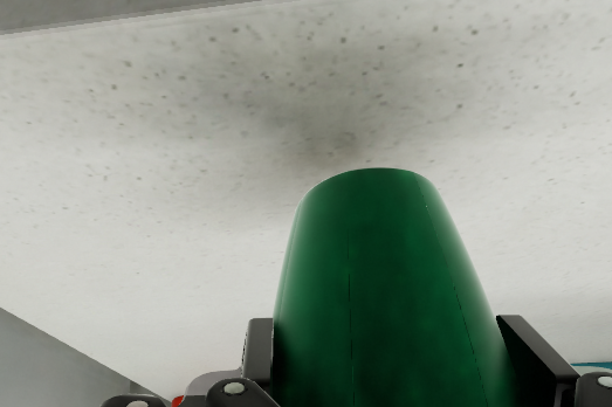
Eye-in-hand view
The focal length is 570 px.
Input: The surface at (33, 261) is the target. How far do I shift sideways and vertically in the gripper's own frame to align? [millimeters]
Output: left by 165, down by 22
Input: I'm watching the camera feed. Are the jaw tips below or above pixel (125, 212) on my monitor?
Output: below
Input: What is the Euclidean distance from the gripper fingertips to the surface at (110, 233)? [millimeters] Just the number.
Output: 166
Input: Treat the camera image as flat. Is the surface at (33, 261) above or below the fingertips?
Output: above
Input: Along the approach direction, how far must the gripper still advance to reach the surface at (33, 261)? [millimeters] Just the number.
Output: 146
